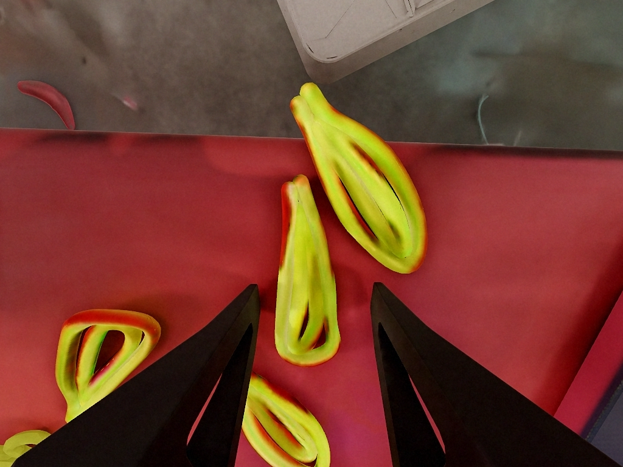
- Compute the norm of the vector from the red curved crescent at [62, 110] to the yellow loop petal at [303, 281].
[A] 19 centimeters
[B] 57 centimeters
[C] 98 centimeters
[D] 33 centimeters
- [C] 98 centimeters
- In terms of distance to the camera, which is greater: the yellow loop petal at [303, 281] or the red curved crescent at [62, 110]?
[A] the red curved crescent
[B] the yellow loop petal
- [A] the red curved crescent
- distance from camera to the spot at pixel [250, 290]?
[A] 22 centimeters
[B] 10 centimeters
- [B] 10 centimeters
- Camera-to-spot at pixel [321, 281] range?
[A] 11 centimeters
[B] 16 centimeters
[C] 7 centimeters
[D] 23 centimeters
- [A] 11 centimeters
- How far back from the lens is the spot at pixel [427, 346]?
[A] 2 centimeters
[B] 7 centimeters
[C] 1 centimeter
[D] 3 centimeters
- [B] 7 centimeters
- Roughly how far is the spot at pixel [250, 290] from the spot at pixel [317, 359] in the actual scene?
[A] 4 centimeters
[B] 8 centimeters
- [A] 4 centimeters
